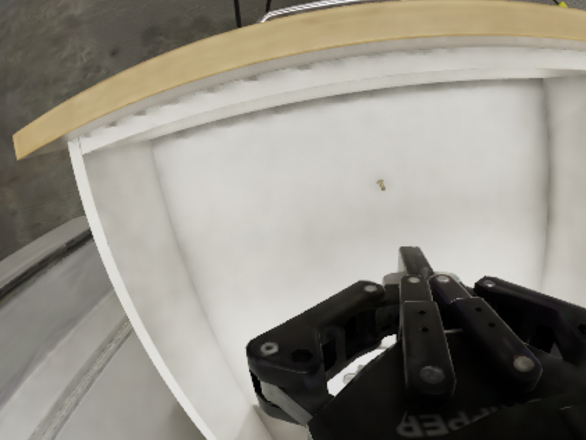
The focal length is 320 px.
Give the range difference of the spot at column 149, row 91 relative to the spot at column 507, row 390. [mm]

79

The spot at column 141, row 180 is how far from the camera in mm?

255

More than 2400 mm between the camera and the spot at column 43, row 36? Yes or no?

No

What is the range offset of the spot at column 57, row 215 behind the spot at column 446, row 116 in mm?

985

If I'm looking through this camera, how far away is the spot at column 224, row 7 in mm?

848

